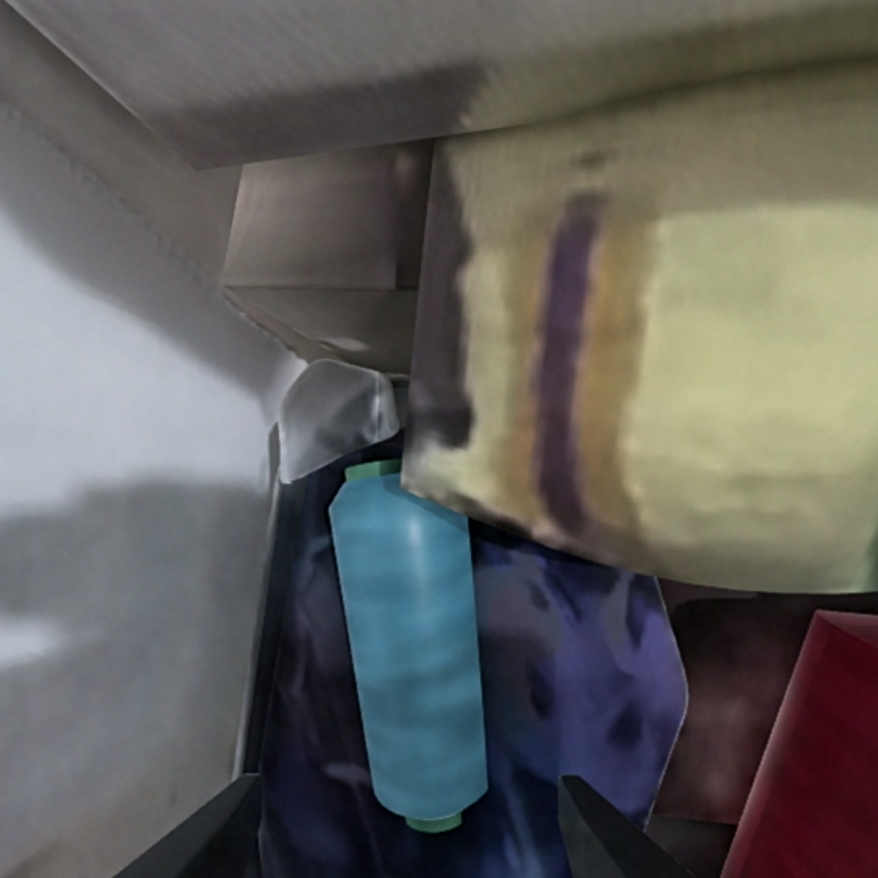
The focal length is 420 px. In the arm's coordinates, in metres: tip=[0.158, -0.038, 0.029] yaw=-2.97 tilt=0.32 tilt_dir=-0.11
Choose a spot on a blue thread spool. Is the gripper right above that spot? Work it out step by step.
Blue thread spool: pixel (392, 569)
Spot straight below the gripper: (459, 694)
Error right in the image ≈ -0.018 m
Error up in the image ≈ 0.040 m
Image right, in the arm's axes = (cos(yaw), sin(yaw)) = (cos(-2.97), sin(-2.97)) = (-0.985, -0.171)
Image up, in the arm's axes = (-sin(yaw), cos(yaw)) = (0.171, -0.985)
Move = error right × image right + error up × image up = -0.018 × (-0.985, -0.171) + 0.040 × (0.171, -0.985) = (0.025, -0.036) m
Target = tip + move = (0.158, -0.038) + (0.025, -0.036) = (0.183, -0.074) m
Distance to move = √(0.025² + (-0.036)²) = 0.044 m
Lined up (within 0.02 m)? 0.044 ≥ 0.02, so no
